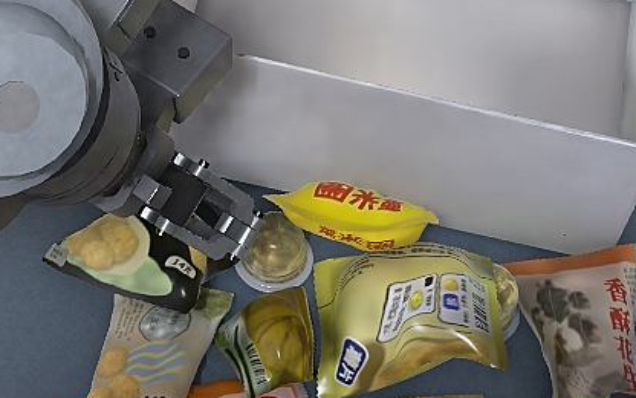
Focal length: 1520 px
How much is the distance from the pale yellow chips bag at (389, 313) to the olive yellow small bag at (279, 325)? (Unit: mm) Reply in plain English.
I get 61 millimeters.
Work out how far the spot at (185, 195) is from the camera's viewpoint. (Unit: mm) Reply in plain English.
Estimated at 728 millimeters.
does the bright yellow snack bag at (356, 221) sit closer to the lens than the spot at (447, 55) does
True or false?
True.
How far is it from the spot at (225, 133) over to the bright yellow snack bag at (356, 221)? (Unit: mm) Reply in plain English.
It's about 109 millimeters.
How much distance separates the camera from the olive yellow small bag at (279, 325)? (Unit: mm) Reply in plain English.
Approximately 839 millimeters.
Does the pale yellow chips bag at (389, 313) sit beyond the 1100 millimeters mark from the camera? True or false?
False.
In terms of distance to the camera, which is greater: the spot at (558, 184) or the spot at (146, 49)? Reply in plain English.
The spot at (558, 184) is farther.
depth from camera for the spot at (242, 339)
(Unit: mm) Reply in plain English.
It's roughly 849 millimeters from the lens.
